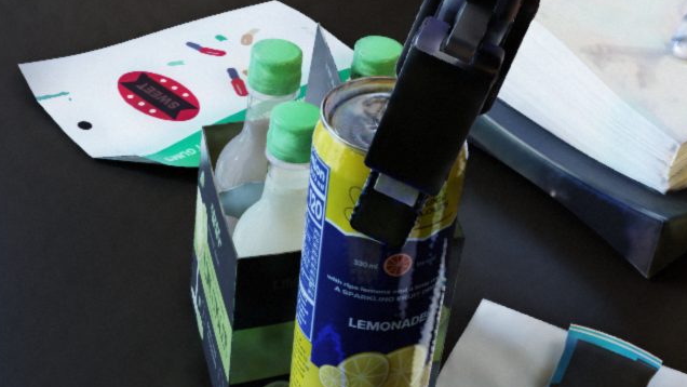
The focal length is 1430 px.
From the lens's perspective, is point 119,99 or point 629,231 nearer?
point 629,231

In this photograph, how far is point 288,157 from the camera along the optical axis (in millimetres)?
632

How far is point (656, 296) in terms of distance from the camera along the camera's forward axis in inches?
32.80

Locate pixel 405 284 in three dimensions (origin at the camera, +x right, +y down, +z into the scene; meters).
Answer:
(0.023, 0.034, 0.534)

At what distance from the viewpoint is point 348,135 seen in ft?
1.692

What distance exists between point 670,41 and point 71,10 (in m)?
0.420

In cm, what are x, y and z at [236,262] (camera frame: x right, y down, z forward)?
(-4.8, 3.0, 63.8)

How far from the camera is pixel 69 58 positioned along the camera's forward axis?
3.127 feet

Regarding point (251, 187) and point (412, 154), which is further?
point (251, 187)

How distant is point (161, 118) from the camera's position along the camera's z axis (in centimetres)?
91.1

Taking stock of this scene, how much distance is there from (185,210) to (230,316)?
0.197 metres

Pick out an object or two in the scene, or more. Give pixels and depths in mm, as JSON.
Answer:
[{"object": "blue snack packet", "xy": [622, 372], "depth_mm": 738}, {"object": "black slab", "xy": [648, 229], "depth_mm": 832}]

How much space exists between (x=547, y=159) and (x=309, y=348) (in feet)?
1.160

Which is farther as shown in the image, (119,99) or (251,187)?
(119,99)

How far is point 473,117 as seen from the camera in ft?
1.425

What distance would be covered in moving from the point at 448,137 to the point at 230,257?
0.227 metres

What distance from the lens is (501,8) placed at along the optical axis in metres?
0.442

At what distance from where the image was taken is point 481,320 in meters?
0.792
